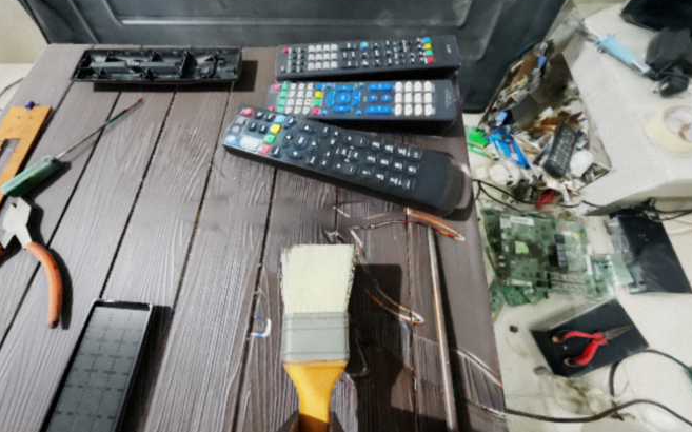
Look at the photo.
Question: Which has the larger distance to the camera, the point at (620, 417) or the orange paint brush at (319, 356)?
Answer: The point at (620, 417) is further away.

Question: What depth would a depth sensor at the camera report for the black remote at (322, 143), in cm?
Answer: Somewhere near 20.4 cm.

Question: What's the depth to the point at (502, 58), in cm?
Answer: 57.3 cm or so.

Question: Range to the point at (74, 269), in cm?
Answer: That's 17.7 cm.

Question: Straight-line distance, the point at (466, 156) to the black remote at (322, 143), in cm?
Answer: The distance is about 12.7 cm.

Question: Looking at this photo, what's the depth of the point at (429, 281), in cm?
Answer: Depth: 18.5 cm.

